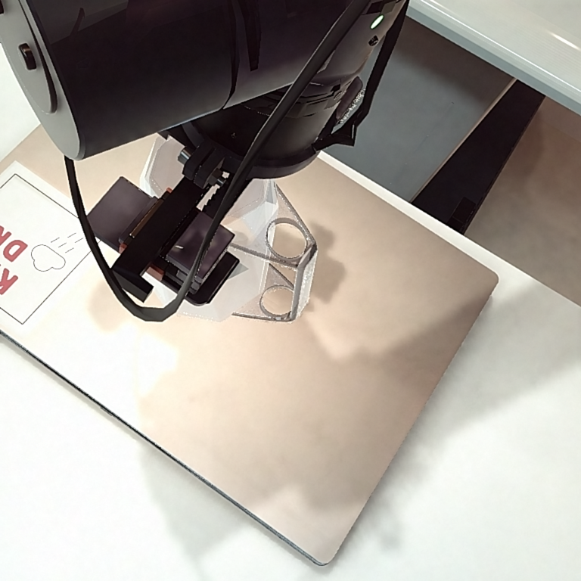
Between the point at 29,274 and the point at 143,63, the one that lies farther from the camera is the point at 29,274.
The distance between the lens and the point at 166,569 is 399mm.
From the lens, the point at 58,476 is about 411mm away.
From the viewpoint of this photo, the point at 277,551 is 410mm away.
